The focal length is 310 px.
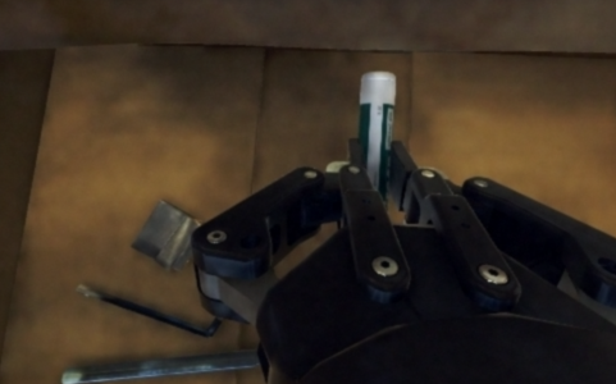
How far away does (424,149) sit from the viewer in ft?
0.74

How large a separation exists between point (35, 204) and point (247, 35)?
0.705ft

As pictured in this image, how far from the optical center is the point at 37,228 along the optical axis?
0.760 ft

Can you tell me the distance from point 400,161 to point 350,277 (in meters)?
0.08

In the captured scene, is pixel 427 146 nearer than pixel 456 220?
No

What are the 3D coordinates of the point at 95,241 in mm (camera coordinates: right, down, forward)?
(-154, 33, 231)

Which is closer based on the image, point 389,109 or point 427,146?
point 389,109

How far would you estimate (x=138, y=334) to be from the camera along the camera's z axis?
230mm

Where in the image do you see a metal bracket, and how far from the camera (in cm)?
[155,243], 22.5 cm

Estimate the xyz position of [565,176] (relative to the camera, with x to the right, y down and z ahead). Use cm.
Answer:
(17.7, -1.4, 22.3)

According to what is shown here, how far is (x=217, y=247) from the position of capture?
0.09 meters

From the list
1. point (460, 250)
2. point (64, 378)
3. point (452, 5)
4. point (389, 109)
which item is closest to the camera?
point (460, 250)

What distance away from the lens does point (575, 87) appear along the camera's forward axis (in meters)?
0.22

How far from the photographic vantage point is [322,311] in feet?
0.25

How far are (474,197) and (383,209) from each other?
0.04 m

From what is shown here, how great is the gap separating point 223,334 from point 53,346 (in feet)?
0.39

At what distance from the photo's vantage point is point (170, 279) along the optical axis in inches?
9.02

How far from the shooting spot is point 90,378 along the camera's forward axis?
0.22 m

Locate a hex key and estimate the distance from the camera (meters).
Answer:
(132, 307), 0.225 meters
